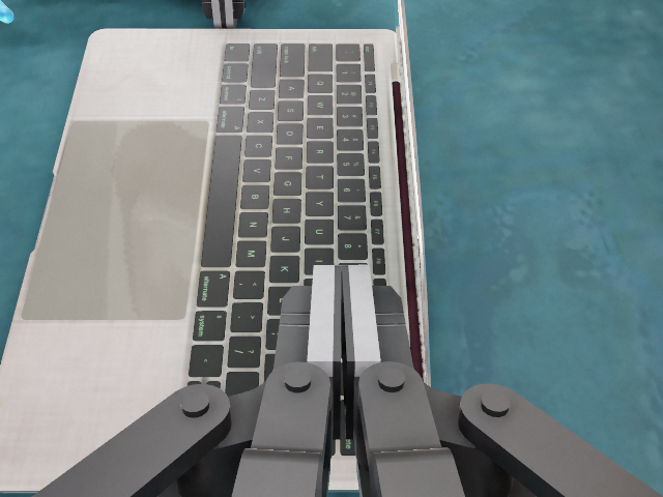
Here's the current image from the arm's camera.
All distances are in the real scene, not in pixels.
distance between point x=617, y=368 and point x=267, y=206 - 21 centimetres
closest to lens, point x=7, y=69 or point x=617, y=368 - point x=617, y=368
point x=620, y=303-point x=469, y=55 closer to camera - point x=620, y=303
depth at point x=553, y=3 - 49 centimetres
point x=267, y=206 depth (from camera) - 38 centimetres
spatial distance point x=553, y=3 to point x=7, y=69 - 39 centimetres
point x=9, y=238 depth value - 38 centimetres
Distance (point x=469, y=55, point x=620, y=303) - 20 centimetres
